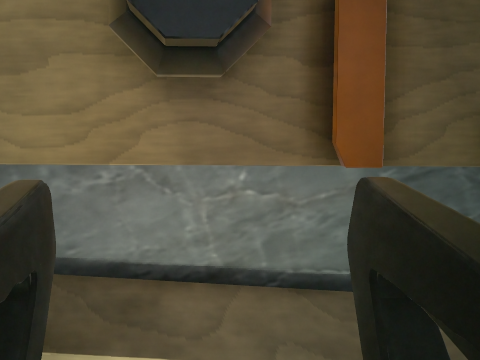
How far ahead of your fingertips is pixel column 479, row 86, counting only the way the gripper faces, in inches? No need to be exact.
2 inches.
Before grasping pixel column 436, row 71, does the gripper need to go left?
No.
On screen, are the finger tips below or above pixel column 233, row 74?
Below.
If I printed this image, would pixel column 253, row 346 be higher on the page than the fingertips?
No.
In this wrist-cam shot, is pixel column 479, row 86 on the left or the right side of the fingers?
Right.
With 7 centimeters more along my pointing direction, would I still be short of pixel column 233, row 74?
No.
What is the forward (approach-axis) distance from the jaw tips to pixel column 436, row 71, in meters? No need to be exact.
0.05 meters.
